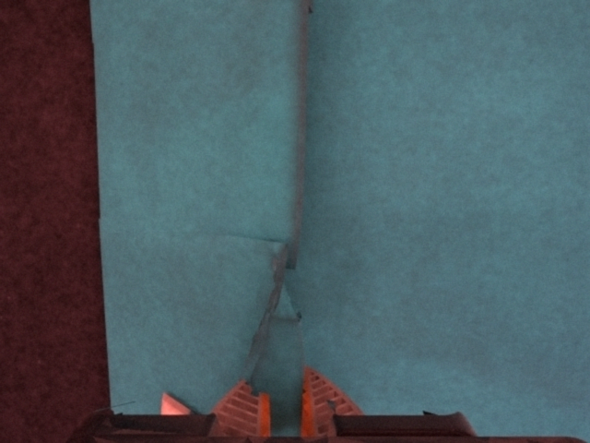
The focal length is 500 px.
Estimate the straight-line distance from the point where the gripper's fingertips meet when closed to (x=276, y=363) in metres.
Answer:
0.018

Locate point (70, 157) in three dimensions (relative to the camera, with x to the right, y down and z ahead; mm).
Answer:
(-82, -23, 183)

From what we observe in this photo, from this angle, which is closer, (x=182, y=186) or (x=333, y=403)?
(x=333, y=403)

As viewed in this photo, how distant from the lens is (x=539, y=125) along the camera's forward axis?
0.173 metres

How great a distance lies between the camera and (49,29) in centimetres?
17.6

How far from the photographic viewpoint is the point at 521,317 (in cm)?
18.3

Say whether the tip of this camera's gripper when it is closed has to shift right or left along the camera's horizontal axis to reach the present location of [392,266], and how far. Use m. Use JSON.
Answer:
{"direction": "right", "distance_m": 0.038}

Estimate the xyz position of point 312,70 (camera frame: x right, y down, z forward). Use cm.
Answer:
(0.6, -5.1, 17.2)

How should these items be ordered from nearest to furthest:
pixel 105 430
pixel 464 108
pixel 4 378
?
pixel 105 430
pixel 464 108
pixel 4 378

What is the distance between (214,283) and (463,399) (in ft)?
0.343

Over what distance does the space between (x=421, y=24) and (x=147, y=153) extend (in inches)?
3.98

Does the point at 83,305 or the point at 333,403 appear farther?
the point at 83,305

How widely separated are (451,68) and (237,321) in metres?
0.110

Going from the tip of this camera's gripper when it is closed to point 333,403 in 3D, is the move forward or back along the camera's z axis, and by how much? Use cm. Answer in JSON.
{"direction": "back", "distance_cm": 6.5}

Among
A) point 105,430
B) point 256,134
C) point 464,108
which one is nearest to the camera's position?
point 105,430

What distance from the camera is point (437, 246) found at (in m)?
0.180

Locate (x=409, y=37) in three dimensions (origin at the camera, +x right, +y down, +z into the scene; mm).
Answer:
(39, -62, 170)

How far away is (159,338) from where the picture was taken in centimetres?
17.6

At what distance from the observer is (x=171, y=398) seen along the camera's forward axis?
0.174m

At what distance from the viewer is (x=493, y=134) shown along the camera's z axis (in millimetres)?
174

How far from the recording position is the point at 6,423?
20.0cm

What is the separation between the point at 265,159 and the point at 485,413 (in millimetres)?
128

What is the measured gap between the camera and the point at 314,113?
17.4cm

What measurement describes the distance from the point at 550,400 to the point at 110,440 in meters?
0.177

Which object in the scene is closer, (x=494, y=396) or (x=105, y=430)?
(x=105, y=430)

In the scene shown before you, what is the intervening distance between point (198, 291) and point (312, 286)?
0.140ft

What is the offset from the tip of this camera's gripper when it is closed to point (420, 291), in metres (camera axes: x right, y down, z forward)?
(0.048, -0.022, 0.040)
